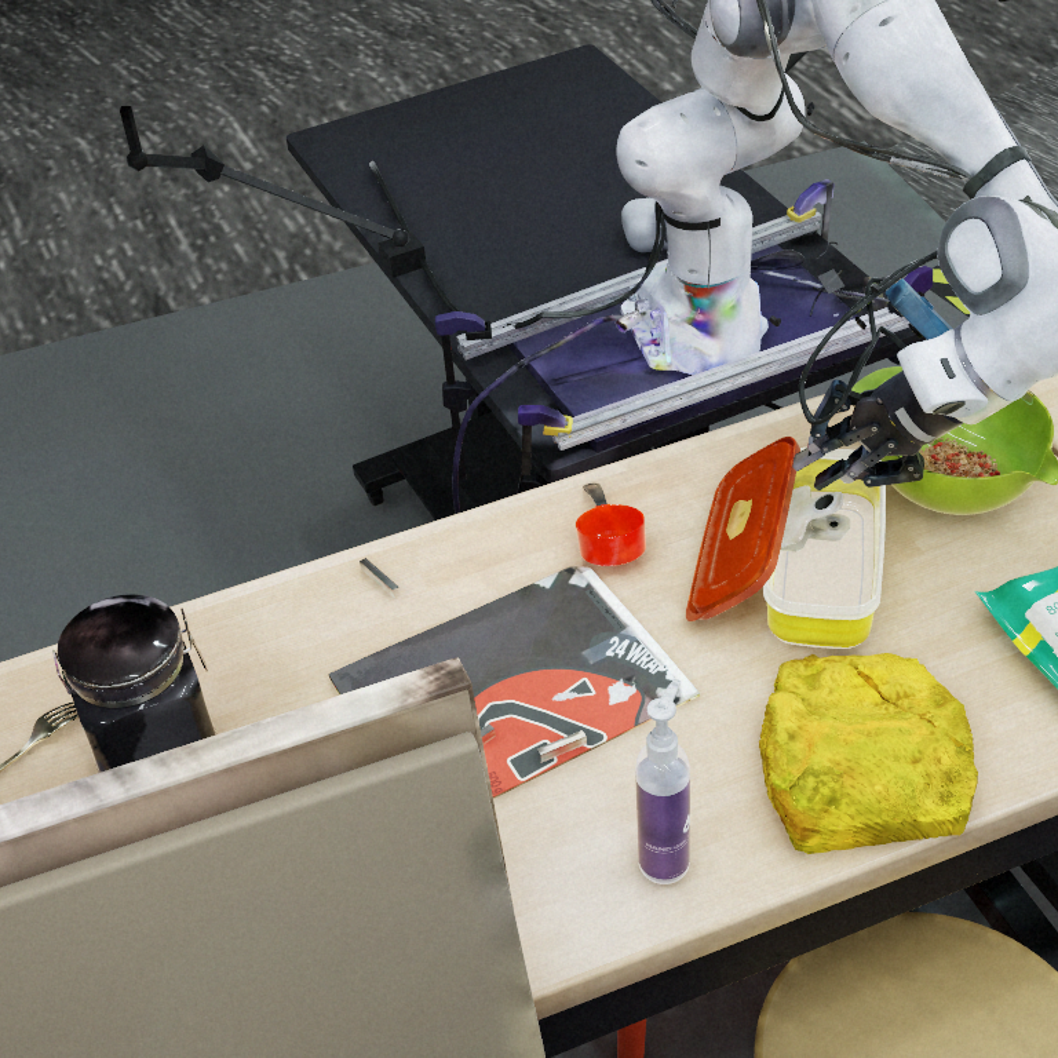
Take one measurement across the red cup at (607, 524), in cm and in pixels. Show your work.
Actual span ≈ 7.6 cm
Edges: (575, 524), (644, 524)
Span in pixels = 644 − 575 = 69 px
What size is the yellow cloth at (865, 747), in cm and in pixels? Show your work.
Actual span ≈ 19.1 cm
Edges: (761, 760), (972, 734)
Span in pixels = √((972 − 761)² + (760 − 734)²) = 213 px
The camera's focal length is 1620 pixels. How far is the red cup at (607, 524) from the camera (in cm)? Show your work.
Distance from the camera = focal length × actual span ÷ span in pixels = 1620 × 7.6 ÷ 69 = 178.4 cm
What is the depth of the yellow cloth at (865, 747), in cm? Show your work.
Distance from the camera = focal length × actual span ÷ span in pixels = 1620 × 19.1 ÷ 213 = 145.3 cm
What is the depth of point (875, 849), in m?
1.426
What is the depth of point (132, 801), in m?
1.061
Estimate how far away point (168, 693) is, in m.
1.450
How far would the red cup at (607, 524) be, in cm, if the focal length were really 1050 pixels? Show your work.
Distance from the camera = focal length × actual span ÷ span in pixels = 1050 × 7.6 ÷ 69 = 115.7 cm
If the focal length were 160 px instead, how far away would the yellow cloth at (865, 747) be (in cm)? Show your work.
Distance from the camera = focal length × actual span ÷ span in pixels = 160 × 19.1 ÷ 213 = 14.3 cm
